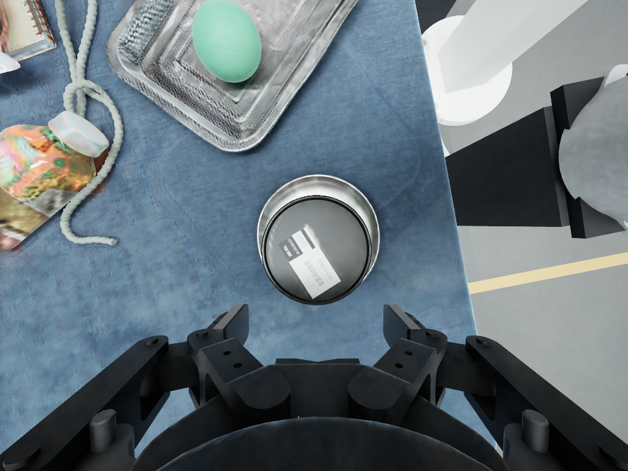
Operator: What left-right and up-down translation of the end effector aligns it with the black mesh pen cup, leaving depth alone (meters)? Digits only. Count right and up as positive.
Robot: [-0.005, 0.043]
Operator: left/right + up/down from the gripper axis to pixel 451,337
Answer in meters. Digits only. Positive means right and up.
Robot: [0.163, -0.077]
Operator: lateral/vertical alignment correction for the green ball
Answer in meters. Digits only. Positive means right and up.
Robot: [-0.083, 0.216]
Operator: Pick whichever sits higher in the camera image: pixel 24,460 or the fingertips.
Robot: The fingertips
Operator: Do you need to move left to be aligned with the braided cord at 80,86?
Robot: Yes
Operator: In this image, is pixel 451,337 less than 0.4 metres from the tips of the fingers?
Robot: Yes
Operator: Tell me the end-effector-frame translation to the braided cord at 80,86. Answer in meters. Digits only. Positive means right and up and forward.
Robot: [-0.243, 0.201, 0.100]
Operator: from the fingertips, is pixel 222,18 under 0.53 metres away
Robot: Yes
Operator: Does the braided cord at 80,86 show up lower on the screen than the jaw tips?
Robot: No
